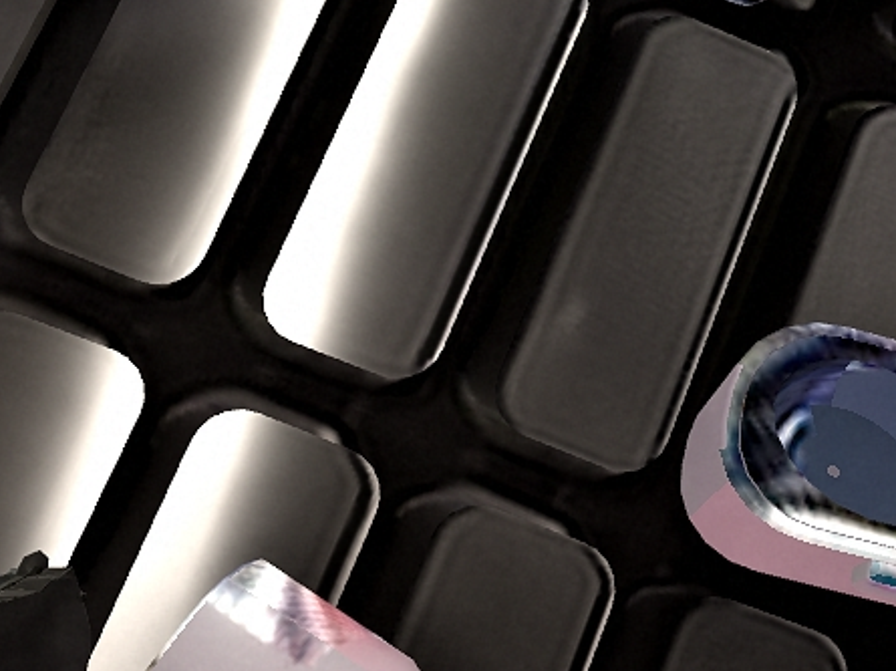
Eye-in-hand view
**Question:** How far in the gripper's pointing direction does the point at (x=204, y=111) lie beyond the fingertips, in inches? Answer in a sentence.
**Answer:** The fingertips would come level with the point at (x=204, y=111) after a forward move of 3.4 in.

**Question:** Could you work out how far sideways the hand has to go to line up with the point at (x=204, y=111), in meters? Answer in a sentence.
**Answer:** The sideways correction needed to align the end effector with the point at (x=204, y=111) is 0.044 m to the left.

